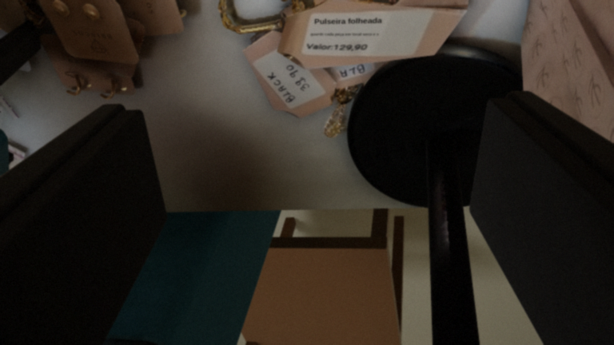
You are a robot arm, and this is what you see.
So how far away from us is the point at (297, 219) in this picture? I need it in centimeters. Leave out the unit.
147.7
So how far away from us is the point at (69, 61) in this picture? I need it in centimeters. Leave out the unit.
28.3
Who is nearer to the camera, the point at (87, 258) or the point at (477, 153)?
point at (87, 258)
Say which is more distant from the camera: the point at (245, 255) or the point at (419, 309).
point at (419, 309)
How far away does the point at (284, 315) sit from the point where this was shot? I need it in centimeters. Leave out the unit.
102.1
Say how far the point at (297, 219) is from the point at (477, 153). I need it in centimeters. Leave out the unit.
123.0
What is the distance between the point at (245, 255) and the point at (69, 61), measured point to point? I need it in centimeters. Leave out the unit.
30.4
